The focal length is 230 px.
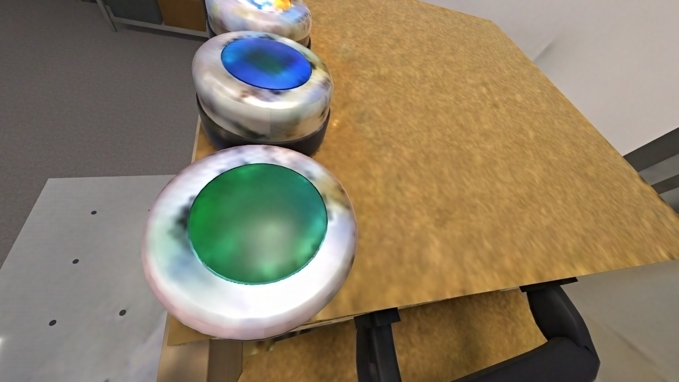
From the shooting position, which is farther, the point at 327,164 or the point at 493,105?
the point at 493,105

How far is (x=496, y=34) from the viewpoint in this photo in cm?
36.7

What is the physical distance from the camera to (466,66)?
27.5cm

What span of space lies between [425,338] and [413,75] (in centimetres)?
33.5

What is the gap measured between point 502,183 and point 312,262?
6.75 inches

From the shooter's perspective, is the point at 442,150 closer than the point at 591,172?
Yes

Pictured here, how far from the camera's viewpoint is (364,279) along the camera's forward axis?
113mm

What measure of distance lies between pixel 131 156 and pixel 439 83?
1.77 meters

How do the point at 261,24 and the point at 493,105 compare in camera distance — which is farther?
the point at 493,105

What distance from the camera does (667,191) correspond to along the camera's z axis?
0.25 meters

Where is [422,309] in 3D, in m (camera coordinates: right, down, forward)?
(0.122, 0.174, 0.345)

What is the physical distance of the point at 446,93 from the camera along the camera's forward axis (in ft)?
0.75

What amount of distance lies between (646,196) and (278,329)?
0.35m

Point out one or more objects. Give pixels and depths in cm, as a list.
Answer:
- green-topped button [293, 297]: 6.7 cm
- green button lens [236, 228]: 7.0 cm
- blue button lens [247, 58]: 11.1 cm
- blue-topped button [308, 103]: 11.1 cm

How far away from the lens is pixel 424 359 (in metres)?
0.31

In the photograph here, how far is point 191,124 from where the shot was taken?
162.1 centimetres

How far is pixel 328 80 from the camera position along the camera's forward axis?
124 millimetres

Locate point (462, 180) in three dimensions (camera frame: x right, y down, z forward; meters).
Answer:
(0.089, -0.007, 0.168)
